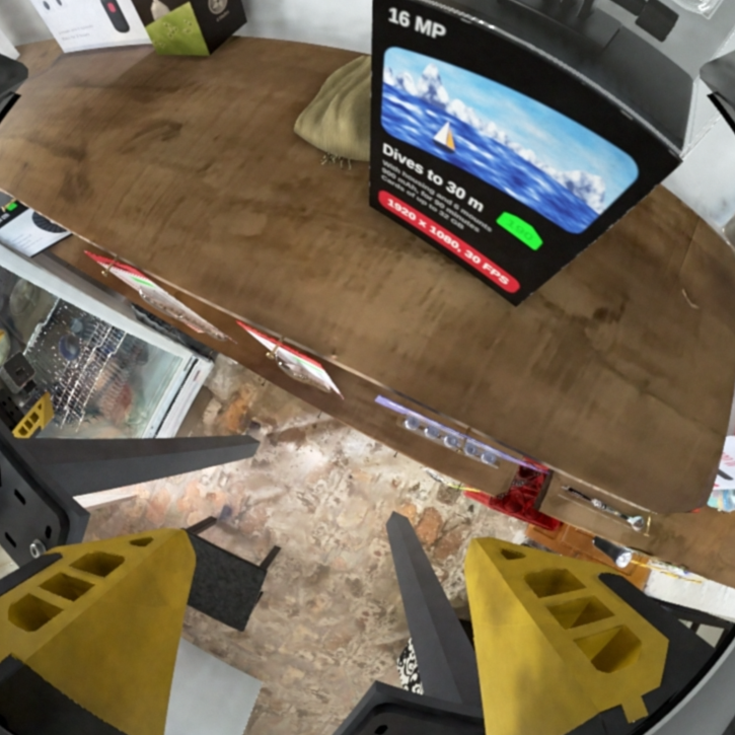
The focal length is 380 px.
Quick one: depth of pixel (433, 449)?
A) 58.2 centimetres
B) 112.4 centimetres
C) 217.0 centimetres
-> A
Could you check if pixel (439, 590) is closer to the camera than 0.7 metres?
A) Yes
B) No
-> A
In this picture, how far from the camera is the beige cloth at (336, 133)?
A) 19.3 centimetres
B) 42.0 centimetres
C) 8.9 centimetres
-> A
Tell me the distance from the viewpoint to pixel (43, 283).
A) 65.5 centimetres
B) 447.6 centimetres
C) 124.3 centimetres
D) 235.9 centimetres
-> A
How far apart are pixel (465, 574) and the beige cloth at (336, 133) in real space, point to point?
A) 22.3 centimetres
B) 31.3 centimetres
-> A
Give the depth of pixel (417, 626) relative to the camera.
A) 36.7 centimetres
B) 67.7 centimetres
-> A
